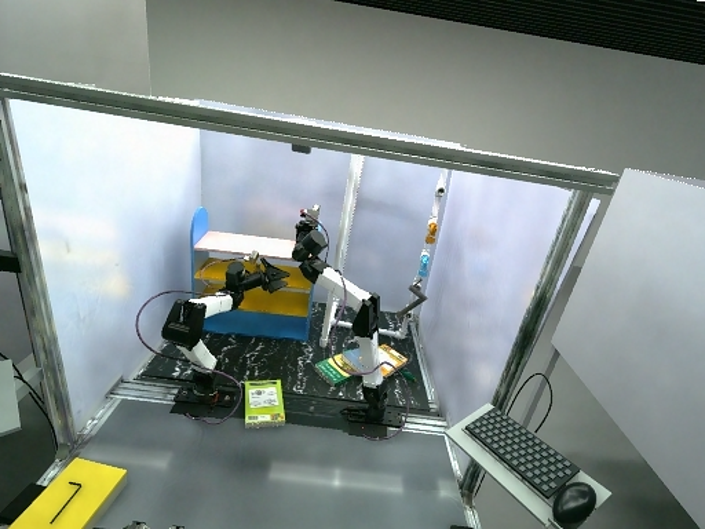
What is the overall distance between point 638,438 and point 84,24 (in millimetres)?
2832

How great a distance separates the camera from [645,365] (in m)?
1.539

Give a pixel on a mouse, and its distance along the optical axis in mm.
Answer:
[583,496], 694 mm

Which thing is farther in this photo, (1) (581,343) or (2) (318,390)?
(1) (581,343)

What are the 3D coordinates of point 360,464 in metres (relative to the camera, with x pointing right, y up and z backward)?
(0.024, -0.632, -1.194)

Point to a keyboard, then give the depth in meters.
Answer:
(495, 429), 0.873 meters

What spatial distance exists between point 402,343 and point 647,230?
1.167 meters

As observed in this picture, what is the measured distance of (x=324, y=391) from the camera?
1.461 meters

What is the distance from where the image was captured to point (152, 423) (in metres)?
1.220

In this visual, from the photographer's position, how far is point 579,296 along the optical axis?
2.002 meters

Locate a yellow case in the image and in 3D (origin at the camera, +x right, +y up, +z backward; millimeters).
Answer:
(46, 507), at (-734, -582, -907)

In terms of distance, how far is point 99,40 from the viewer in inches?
63.00

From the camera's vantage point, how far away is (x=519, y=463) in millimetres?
787

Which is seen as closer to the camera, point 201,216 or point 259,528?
point 259,528

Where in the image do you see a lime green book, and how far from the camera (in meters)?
(259,409), 1.304 meters

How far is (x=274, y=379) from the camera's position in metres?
1.483

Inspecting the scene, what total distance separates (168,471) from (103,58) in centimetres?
166.5

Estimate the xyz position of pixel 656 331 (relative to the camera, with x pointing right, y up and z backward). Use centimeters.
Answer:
(121.0, -26.6, -151.0)

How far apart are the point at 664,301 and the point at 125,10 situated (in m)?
2.464

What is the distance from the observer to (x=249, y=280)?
4.565ft
